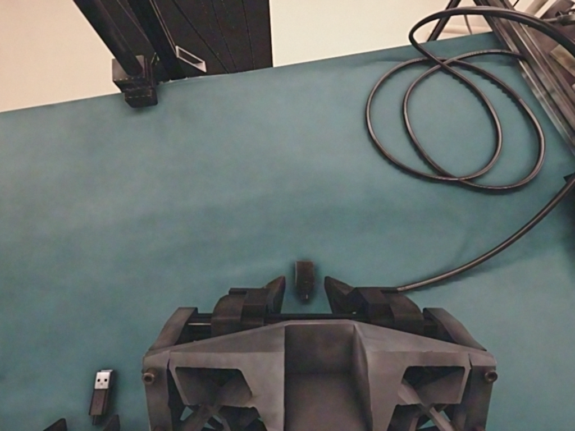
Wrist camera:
Prompt: please estimate depth for the usb plug at (97, 402)
Report lengths in centimeters. Format: JSON
Response: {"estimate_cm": 18.7}

Prompt: Looking at this photo, what's the depth of pixel (41, 429)? Report lengths in centimeters. Format: JSON
Response: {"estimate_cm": 18.7}

Prompt: How far is pixel (415, 46) from where the picture was taken? Report lengths in centimeters. Format: JSON
Response: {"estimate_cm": 27.7}

Prompt: how far away is pixel (196, 152) from the usb plug at (97, 402)
Report lengths in centimeters. Format: JSON
Response: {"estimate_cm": 24.5}

Prompt: Tell me which of pixel (151, 235) and pixel (306, 130) sits nearer to the lens. Format: JSON
Response: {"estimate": "pixel (151, 235)"}

Prompt: What's the camera depth reading for pixel (196, 152)? Report lengths in centimeters. Format: JSON
Response: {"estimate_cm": 26.1}

Prompt: What's the z-distance of pixel (265, 174) from the camera? Report lengths in centimeters. Format: JSON
Response: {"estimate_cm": 25.4}

